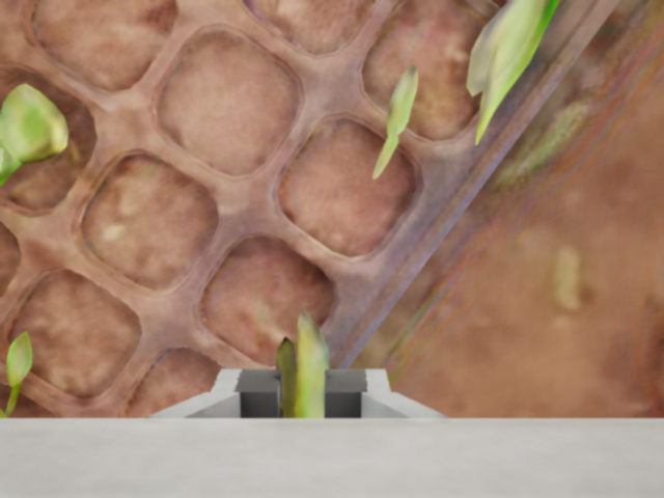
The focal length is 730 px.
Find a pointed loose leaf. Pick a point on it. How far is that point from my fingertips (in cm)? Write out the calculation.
Where the fingertips would meet: pixel (304, 396), depth: about 17.7 cm
Pointed loose leaf: pixel (489, 59), depth: about 20.2 cm
Ahead = object depth - fingertip depth = 20.2 - 17.7 = 2.5 cm
Right of the fingertips: about 5.1 cm
Down from the fingertips: about -8.9 cm
Total distance = sqrt(ahead^2 + right^2 + down^2) = sqrt(2.5^2 + 5.1^2 + (-8.9)^2) = 10.6 cm
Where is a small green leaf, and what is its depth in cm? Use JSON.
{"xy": [15, 364], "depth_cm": 21.4}
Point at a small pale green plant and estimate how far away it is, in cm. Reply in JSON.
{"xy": [28, 125], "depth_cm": 20.1}
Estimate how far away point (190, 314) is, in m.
0.218
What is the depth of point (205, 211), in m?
0.216
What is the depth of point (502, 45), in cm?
20.0
